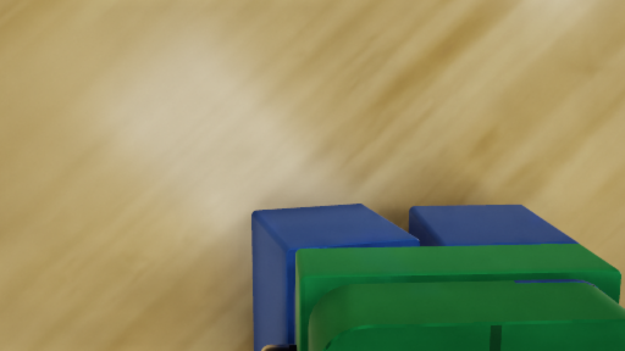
pixel column 21, row 27 distance from viewpoint: 172 mm.
pixel column 127, row 10 camera distance: 178 mm.
pixel column 184, row 82 depth: 185 mm.
distance between pixel column 537, row 346 and pixel column 127, row 10: 118 mm.
camera-to-pixel column 537, row 346 distance: 125 mm.
pixel column 596, row 272 range from camera: 146 mm.
pixel column 73, row 154 depth (from camera): 181 mm.
camera-to-pixel column 263, row 145 distance: 194 mm.
